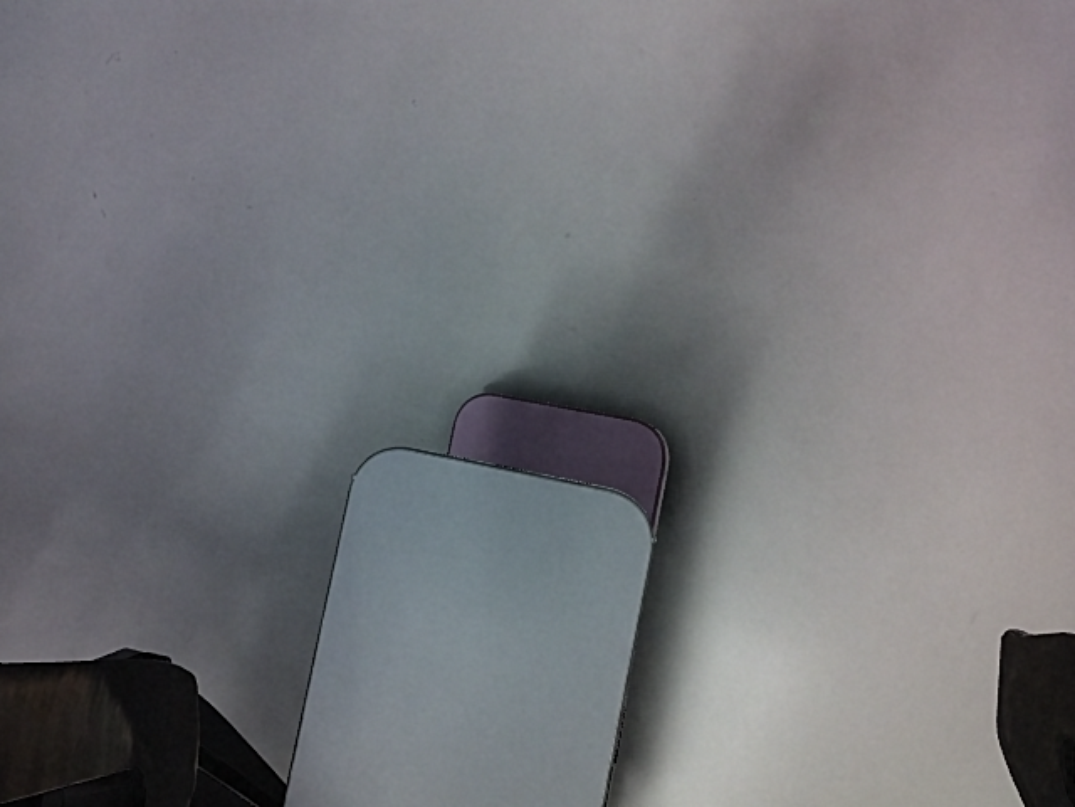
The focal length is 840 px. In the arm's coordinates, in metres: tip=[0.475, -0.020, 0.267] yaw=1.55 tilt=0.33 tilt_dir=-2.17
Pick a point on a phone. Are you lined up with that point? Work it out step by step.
Phone: at (501, 671)
Where the gripper would land: (710, 572)
Error right in the picture ≈ -0.040 m
Error up in the picture ≈ -0.014 m
Picture right, in the arm's axes = (cos(yaw), sin(yaw)) = (cos(1.55), sin(1.55)) = (0.021, 1.000)
Picture up, in the arm's axes = (-sin(yaw), cos(yaw)) = (-1.000, 0.021)
Move = error right × picture right + error up × picture up = -0.040 × (0.021, 1.000) + (-0.014) × (-1.000, 0.021) = (0.013, -0.040) m
Target = tip + move = (0.475, -0.020) + (0.013, -0.040) = (0.488, -0.060) m
Distance to move = √(0.013² + (-0.040)²) = 0.042 m
Lined up (within 0.02 m)? 0.042 ≥ 0.02, so no
